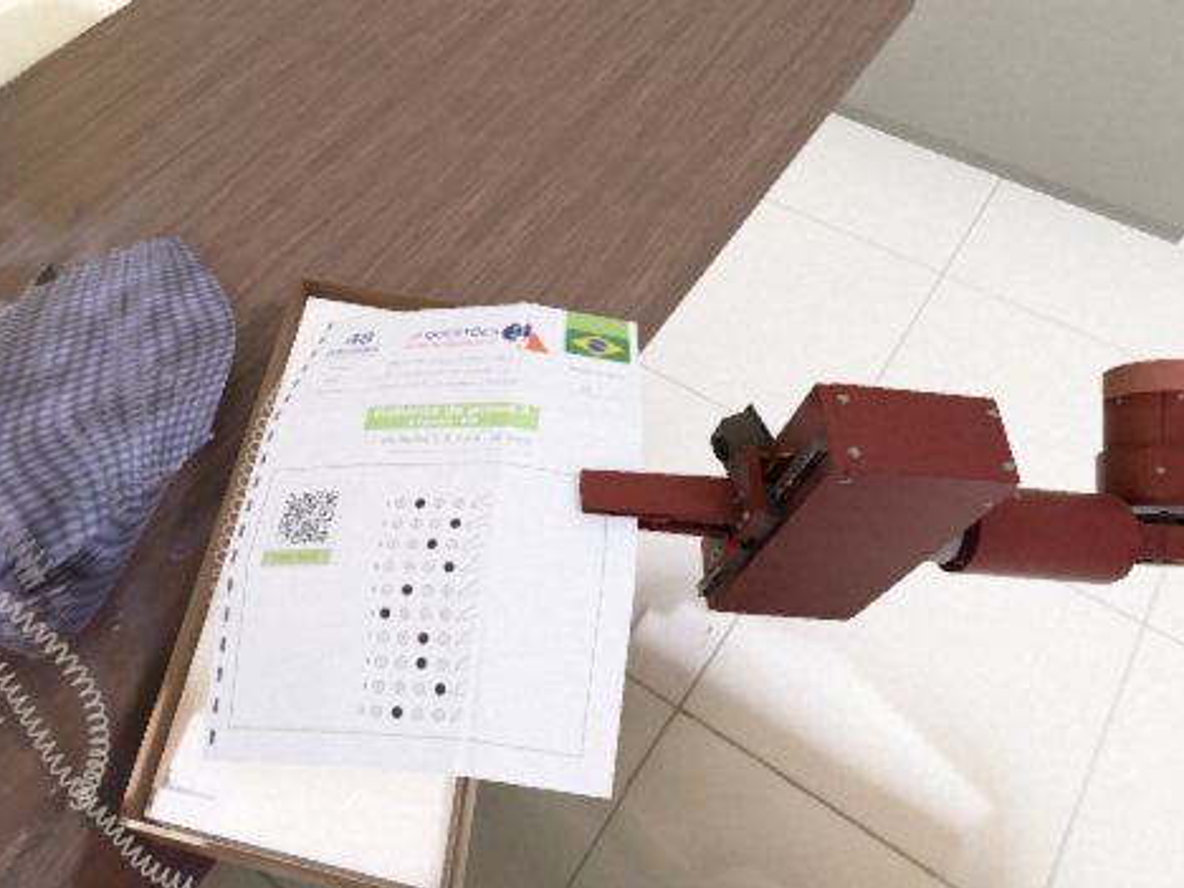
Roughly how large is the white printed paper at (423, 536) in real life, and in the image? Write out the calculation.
Physical size ≈ 20.6 cm
Edges: (227, 518), (634, 557)
Apparent size = sqrt((634 - 227)^2 + (557 - 518)^2) = 409 px
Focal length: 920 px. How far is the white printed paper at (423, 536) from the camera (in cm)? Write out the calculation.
Distance from the camera = focal length * physical size / apparent size = 920 * 20.6 / 409 = 46.3 cm
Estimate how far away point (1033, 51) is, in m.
1.634
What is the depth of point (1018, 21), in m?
1.614
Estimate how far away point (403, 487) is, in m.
0.450
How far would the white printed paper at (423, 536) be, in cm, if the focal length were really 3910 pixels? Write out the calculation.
Distance from the camera = focal length * physical size / apparent size = 3910 * 20.6 / 409 = 196.9 cm
